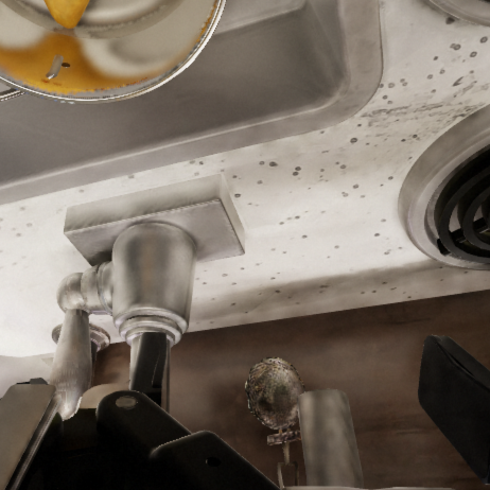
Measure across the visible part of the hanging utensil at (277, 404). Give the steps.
Physical size: about 5.9 cm
Endpoints: (269, 357), (289, 466)
Size in pixels = sqrt((289 - 269)^2 + (466 - 357)^2) = 111 px
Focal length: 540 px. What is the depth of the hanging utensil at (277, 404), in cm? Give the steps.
Distance = focal length * physical size / size in pixels = 540 * 5.9 / 111 = 28.7 cm
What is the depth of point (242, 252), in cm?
30.5
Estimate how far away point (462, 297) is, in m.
0.362
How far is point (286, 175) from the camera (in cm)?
28.0
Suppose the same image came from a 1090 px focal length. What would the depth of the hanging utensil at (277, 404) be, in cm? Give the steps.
Distance = focal length * physical size / size in pixels = 1090 * 5.9 / 111 = 57.9 cm
